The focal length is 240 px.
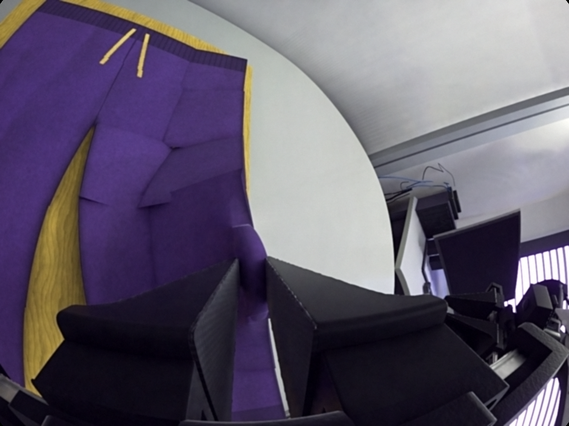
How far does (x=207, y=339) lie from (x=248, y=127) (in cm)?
29.0

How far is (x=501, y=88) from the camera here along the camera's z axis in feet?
1.545

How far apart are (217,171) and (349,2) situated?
589 millimetres

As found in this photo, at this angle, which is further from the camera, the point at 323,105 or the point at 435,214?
the point at 435,214

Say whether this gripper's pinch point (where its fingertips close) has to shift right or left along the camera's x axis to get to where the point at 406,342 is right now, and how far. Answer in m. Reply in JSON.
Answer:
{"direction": "right", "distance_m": 0.038}

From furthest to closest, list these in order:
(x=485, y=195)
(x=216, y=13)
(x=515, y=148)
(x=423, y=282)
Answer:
(x=485, y=195) → (x=423, y=282) → (x=515, y=148) → (x=216, y=13)

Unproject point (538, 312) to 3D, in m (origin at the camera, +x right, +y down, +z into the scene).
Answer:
(0.281, 0.111, 0.146)

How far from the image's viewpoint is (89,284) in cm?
11.7

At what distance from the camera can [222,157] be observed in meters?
0.185

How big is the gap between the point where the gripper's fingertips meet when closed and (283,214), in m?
0.346

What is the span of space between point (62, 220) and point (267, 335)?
17.5cm

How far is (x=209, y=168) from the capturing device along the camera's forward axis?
17.4cm

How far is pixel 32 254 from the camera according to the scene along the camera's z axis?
0.105 meters

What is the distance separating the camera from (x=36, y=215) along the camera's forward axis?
4.41 inches

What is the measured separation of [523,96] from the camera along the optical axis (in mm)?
430

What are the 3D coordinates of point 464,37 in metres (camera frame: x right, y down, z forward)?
(0.521, -0.509, 0.436)

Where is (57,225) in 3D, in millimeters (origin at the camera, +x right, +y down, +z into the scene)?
(-172, 9, 127)

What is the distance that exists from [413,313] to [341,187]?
620 millimetres

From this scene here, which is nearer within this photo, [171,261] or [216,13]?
[171,261]

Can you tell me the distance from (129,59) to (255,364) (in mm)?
318

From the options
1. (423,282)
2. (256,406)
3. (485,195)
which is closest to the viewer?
(256,406)

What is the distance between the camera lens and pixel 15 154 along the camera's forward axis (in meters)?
0.100

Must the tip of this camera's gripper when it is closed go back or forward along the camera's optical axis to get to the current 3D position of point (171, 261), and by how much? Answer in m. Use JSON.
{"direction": "forward", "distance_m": 0.031}

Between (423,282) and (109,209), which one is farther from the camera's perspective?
(423,282)

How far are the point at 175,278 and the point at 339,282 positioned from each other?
117 mm

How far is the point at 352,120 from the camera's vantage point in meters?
0.818

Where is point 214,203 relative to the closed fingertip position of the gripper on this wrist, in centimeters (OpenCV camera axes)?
(-2.6, -3.2, 2.7)
